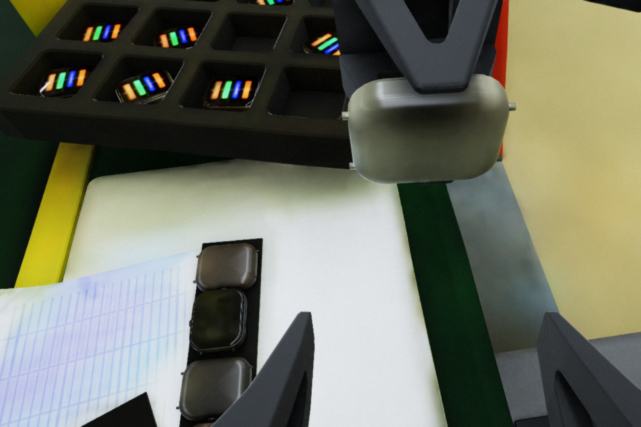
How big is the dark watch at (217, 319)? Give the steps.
Real size ≈ 4.9 cm
Endpoints: (217, 290), (217, 350)
Size in pixels = 350 − 290 = 60 px
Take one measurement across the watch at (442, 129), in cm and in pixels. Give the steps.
Real size ≈ 4.7 cm
Endpoints: (349, 134), (506, 126)
Size in pixels = √((506 − 349)² + (134 − 126)²) = 157 px
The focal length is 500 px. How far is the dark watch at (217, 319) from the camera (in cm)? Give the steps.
Depth = focal length × real size / size in pixels = 500 × 4.9 / 60 = 40.8 cm
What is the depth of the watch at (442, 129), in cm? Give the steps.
Depth = focal length × real size / size in pixels = 500 × 4.7 / 157 = 15.0 cm
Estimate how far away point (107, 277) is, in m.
0.420
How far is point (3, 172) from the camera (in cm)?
53.8
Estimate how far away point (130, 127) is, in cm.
41.3
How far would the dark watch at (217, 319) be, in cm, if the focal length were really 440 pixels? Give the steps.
Depth = focal length × real size / size in pixels = 440 × 4.9 / 60 = 35.9 cm
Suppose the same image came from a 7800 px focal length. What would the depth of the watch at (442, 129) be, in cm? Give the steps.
Depth = focal length × real size / size in pixels = 7800 × 4.7 / 157 = 233.5 cm
